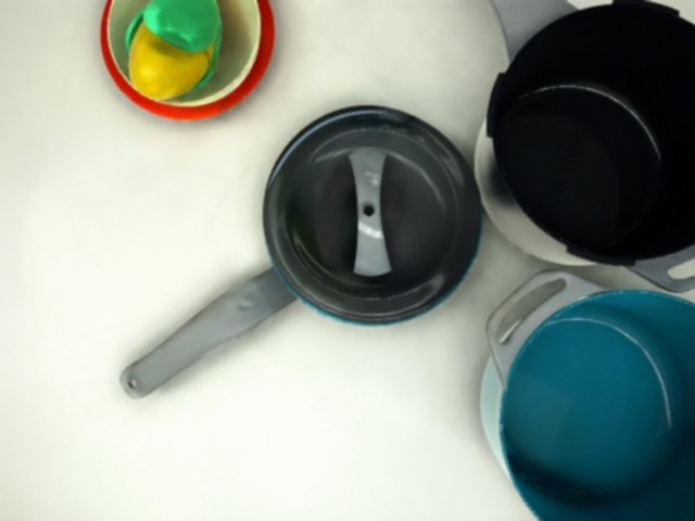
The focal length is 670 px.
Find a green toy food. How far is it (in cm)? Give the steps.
Position in the image: (188, 28)
Opposite edges: (127, 49), (219, 49)
Apparent size = 219 - 127 = 92 px
Actual size: about 4.7 cm
Distance = focal length * actual size / apparent size = 670 * 4.7 / 92 = 34.2 cm
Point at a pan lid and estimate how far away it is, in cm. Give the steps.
Position in the image: (354, 221)
Opposite edges: (262, 213), (481, 213)
Apparent size = 481 - 262 = 219 px
Actual size: about 11.1 cm
Distance = focal length * actual size / apparent size = 670 * 11.1 / 219 = 34.0 cm
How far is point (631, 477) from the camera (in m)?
0.352
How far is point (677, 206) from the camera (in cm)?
34.1
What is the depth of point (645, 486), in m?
0.345
